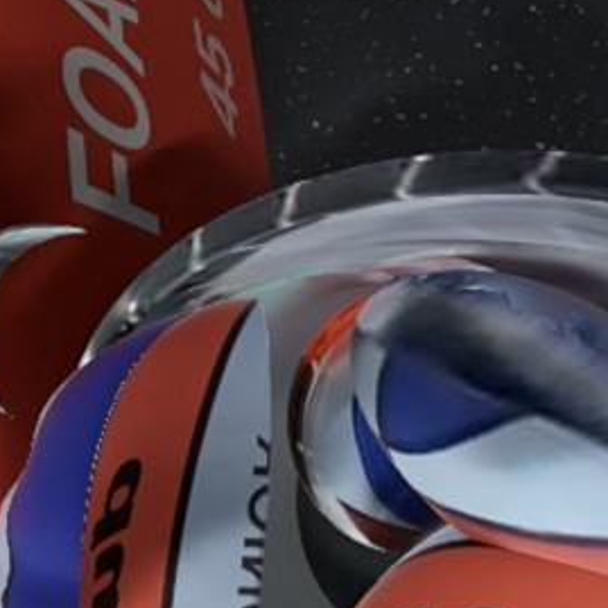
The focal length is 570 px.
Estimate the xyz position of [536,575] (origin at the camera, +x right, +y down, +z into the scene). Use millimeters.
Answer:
(83, 84, 166)

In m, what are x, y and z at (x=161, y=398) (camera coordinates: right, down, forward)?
(-0.031, 0.021, 0.119)

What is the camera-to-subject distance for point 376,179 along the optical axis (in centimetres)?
14.3

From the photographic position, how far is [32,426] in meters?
0.235

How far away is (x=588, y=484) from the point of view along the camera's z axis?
0.517ft

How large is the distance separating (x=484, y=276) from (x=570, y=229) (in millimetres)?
39

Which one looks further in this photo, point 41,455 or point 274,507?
point 274,507

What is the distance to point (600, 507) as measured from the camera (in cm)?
15.6

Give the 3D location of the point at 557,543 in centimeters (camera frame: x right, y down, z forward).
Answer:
(8.7, 7.2, 16.4)

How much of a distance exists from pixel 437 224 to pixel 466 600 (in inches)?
4.93

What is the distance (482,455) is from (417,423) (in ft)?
0.085

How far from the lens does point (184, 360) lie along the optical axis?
0.126 metres

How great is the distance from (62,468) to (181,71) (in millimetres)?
359

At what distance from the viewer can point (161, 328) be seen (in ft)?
0.496

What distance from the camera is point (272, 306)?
272 mm

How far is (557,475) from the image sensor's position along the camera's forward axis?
161 millimetres

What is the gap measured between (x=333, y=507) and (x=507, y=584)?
5.33 inches

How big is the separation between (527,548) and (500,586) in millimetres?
16

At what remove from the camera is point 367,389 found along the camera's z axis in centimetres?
20.8
